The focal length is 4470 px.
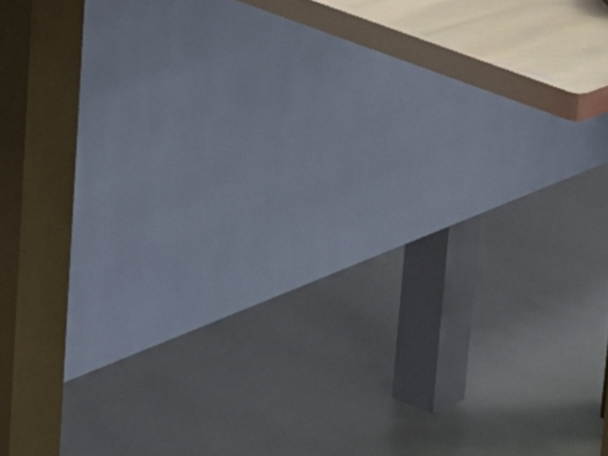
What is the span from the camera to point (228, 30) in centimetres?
298.2

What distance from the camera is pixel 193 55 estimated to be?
2961mm

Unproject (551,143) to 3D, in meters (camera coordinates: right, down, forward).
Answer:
(0.184, -0.063, 3.331)

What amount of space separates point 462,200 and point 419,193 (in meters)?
0.06

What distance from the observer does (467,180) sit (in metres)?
3.26

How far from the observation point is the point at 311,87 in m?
3.07

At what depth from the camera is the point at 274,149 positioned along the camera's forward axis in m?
3.06

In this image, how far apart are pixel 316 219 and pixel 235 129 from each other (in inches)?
5.21

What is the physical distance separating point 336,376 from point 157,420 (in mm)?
170

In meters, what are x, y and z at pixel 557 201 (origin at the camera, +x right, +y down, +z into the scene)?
(0.219, -0.023, 3.852)

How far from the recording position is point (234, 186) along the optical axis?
304.0 centimetres

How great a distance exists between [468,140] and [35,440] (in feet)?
1.82

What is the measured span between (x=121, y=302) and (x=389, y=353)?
58.0cm

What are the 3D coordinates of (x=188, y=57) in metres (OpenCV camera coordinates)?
(-0.076, -0.113, 2.958)

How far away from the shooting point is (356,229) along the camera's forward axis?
3167mm

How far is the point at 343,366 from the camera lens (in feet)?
11.48

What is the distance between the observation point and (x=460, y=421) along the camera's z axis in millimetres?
3418

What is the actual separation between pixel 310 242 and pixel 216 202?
0.396ft
